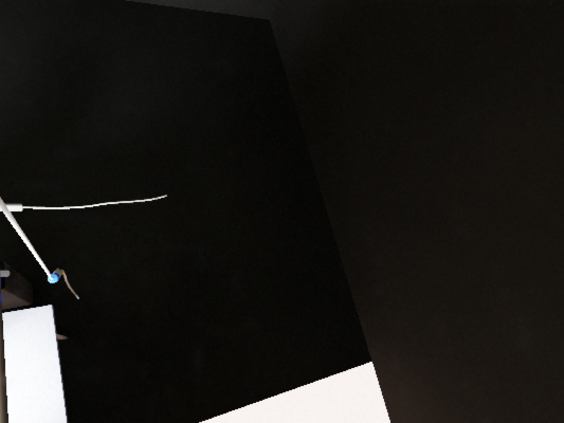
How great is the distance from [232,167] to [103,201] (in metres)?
0.86

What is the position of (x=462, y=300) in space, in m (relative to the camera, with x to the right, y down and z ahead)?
(0.860, 0.427, 1.738)

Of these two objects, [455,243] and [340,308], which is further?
[340,308]

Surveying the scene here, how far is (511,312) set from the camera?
1.54 m

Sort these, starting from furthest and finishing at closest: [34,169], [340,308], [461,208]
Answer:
[340,308] > [34,169] > [461,208]

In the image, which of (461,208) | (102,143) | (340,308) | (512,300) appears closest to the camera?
(512,300)

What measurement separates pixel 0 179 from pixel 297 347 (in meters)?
1.96

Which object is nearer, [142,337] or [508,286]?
[508,286]

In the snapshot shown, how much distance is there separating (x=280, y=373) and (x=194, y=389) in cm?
51.6

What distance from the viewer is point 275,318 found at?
2.21m

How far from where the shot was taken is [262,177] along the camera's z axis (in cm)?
254.0

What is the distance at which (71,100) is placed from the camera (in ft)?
7.09

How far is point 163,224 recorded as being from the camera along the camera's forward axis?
2.13 m

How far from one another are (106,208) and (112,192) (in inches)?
4.23

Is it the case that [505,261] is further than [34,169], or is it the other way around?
[34,169]

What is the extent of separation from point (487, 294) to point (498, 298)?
0.167 feet

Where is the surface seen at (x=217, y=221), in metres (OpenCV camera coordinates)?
(-0.423, 0.066, 2.280)

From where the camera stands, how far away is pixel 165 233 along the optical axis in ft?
6.94

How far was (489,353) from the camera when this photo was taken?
5.407 feet

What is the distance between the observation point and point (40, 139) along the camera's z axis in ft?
6.59

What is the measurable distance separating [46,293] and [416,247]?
6.439 feet

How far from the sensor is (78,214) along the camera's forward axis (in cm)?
195.3

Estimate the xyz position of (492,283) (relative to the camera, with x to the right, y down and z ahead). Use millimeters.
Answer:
(919, 318, 1601)
